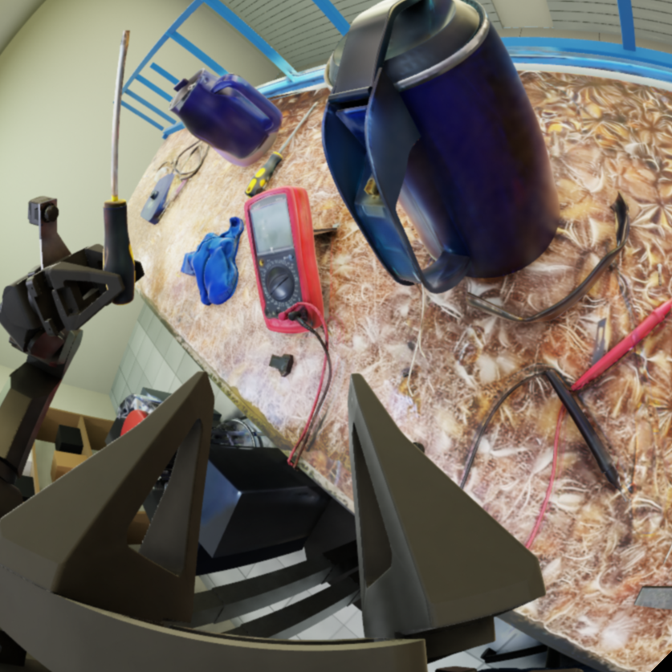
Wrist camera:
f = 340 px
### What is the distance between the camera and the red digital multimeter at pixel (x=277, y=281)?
39.1 centimeters.

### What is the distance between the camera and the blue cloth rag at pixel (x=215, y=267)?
54.2 centimeters.

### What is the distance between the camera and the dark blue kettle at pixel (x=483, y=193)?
20.8 centimeters.

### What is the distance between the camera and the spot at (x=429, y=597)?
3.4 centimeters.

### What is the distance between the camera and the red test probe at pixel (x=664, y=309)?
19.3 centimeters.

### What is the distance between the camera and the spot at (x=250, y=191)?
56.1 centimeters.

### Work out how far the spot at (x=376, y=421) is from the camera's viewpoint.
7.7 centimeters.

